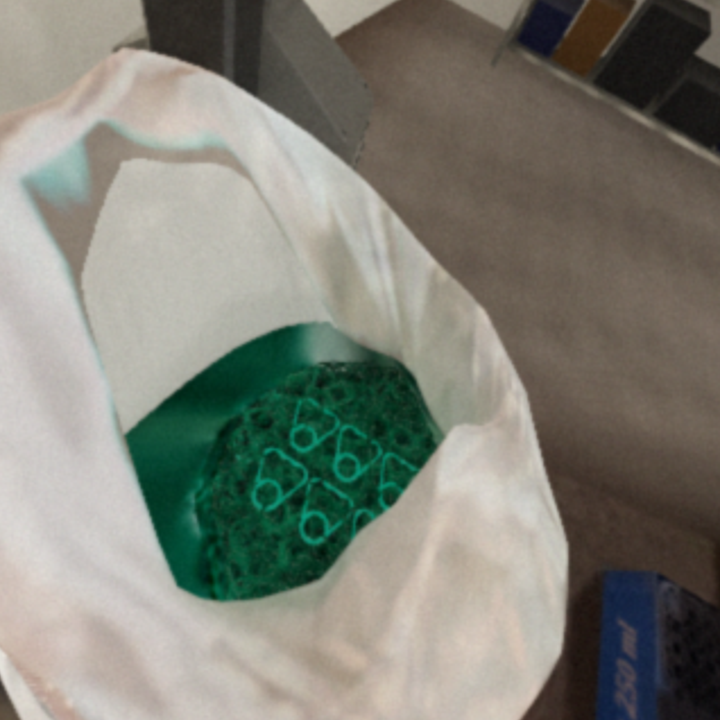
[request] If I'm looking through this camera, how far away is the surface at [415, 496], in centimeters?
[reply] 37 centimetres
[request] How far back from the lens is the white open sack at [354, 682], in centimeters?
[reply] 33 centimetres
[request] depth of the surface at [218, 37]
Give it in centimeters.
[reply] 47 centimetres
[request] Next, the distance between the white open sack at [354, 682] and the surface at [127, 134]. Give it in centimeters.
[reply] 40 centimetres
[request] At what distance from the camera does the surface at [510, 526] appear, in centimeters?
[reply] 40 centimetres
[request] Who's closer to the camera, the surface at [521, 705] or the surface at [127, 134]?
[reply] The surface at [127, 134]
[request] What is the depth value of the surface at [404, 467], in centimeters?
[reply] 56 centimetres
